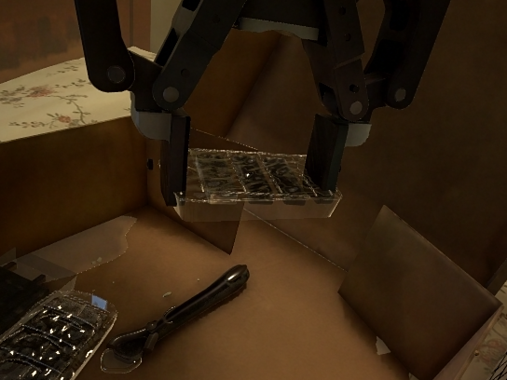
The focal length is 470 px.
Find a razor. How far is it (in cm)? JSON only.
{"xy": [135, 345], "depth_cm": 29.4}
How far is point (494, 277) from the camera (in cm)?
28.7
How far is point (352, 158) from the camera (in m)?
0.403
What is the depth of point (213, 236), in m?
0.393
